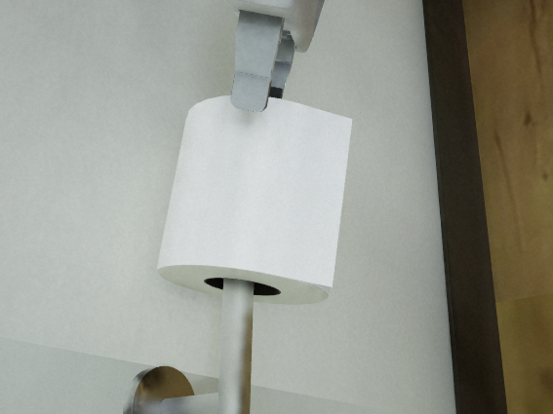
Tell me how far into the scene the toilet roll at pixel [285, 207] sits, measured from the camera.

Looks like 38.6 centimetres.

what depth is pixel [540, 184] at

Its depth is about 85.2 centimetres.

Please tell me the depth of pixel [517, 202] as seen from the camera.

The depth is 86.5 centimetres.

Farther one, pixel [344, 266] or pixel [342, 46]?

I'd go with pixel [342, 46].

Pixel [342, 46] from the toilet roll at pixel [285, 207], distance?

About 38.1 centimetres.

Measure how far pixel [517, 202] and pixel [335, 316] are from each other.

Just about 38.3 centimetres.

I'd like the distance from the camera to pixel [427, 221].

77.4 centimetres from the camera.

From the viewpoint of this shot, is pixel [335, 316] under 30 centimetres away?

Nope.

